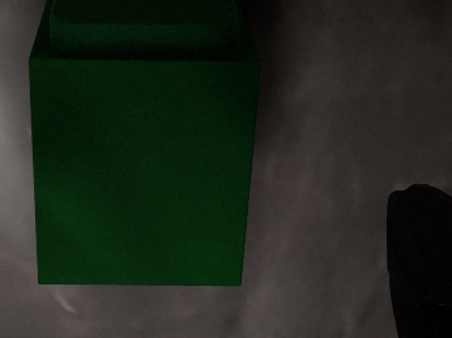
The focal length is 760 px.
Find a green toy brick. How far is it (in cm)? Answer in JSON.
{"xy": [149, 170], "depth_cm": 11.0}
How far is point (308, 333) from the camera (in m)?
0.164
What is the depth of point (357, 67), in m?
0.139
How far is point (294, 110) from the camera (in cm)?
14.2
